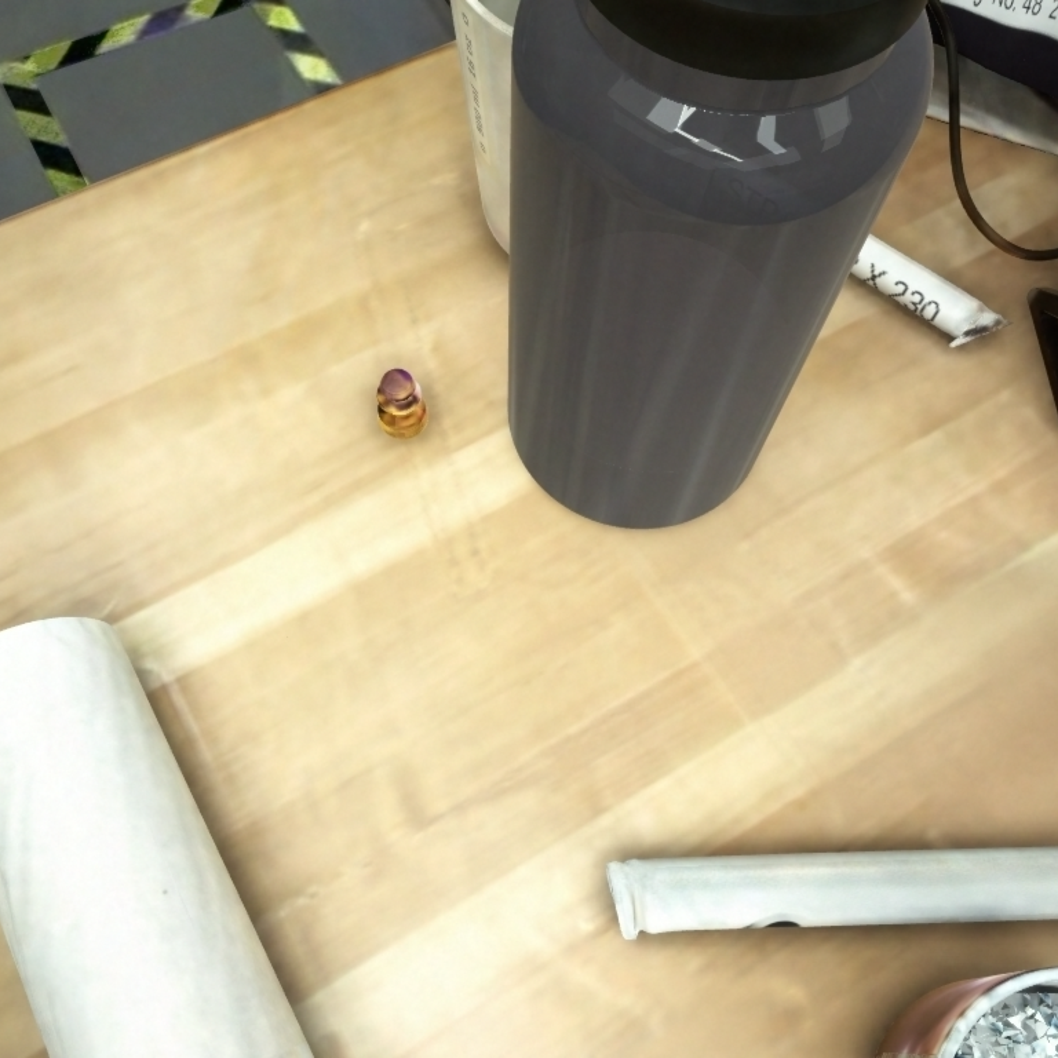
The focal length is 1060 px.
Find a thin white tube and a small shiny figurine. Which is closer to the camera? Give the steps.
Thin white tube: pixel (777, 893), depth ~ 30.0 cm
Small shiny figurine: pixel (396, 420), depth ~ 36.5 cm
Depths: 30.0 < 36.5
Closer to the camera: thin white tube
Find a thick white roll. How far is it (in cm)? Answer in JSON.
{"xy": [156, 929], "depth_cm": 25.9}
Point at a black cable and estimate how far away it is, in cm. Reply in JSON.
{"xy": [951, 77], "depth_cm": 39.0}
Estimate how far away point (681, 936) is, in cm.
30.9
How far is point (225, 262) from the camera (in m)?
0.40
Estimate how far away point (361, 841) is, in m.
0.32
